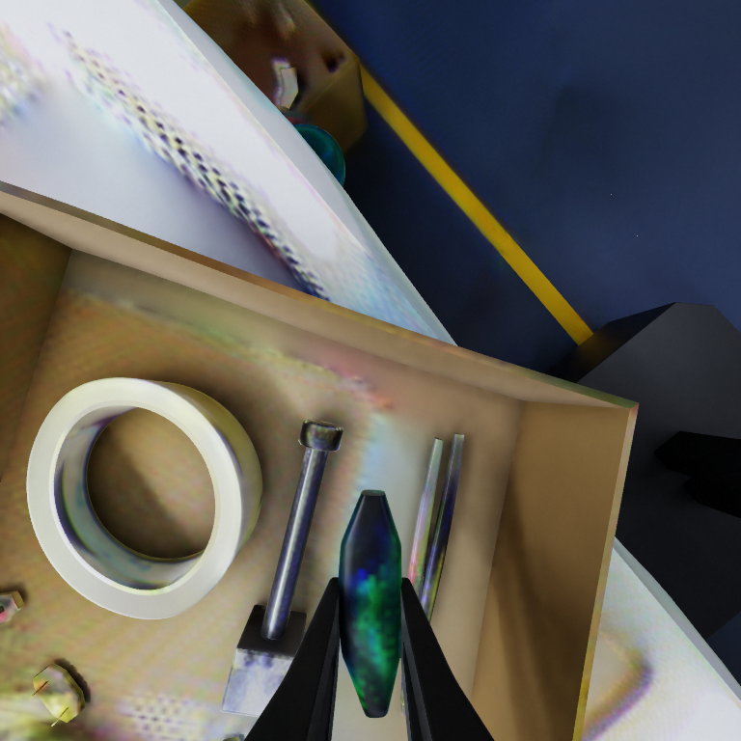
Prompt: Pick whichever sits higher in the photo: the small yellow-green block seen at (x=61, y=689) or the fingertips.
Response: The fingertips.

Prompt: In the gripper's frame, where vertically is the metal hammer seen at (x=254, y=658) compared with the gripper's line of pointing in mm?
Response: 51 mm down.

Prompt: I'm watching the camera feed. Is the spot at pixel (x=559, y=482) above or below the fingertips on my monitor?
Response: Above.

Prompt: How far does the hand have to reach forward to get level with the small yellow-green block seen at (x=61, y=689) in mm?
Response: 13 mm.

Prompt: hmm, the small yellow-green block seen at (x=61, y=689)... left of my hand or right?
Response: Left.

